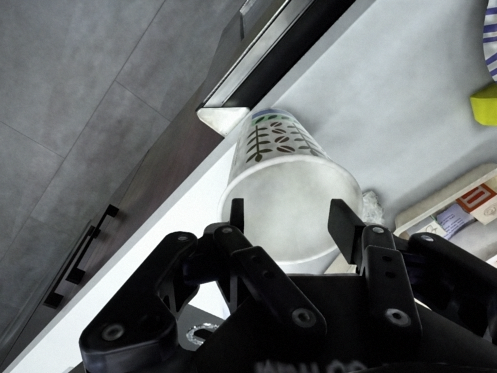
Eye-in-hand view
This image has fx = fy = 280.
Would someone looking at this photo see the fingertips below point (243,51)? Yes.
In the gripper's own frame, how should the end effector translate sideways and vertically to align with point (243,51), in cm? To center point (243,51) on the tool axis, the gripper moves 2.2 cm to the left and 10.3 cm up.
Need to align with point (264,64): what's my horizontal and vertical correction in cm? Needs 0.2 cm to the left and 9.1 cm up to point at point (264,64).
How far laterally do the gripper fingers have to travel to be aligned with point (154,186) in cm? Around 18.5 cm to the left.
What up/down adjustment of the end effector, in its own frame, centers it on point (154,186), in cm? In the gripper's frame, the vertical correction needed to align with point (154,186) is 10.6 cm down.
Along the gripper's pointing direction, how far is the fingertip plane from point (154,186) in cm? 33.1 cm forward.
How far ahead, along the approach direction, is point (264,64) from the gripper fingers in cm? Close to 14.0 cm.
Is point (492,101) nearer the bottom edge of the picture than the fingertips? No.
